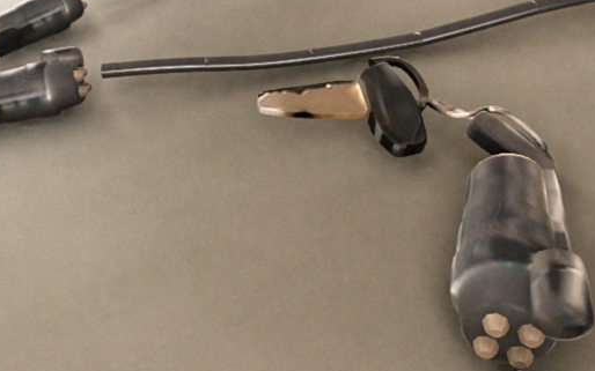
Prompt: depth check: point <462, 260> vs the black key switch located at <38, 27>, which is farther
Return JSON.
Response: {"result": "black key switch located at <38, 27>"}

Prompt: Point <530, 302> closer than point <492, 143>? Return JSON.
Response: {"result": true}

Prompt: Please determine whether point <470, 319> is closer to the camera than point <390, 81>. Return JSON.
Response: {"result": true}

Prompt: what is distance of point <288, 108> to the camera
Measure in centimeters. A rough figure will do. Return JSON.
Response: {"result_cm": 17}

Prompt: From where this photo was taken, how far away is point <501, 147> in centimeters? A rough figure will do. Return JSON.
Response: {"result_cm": 16}

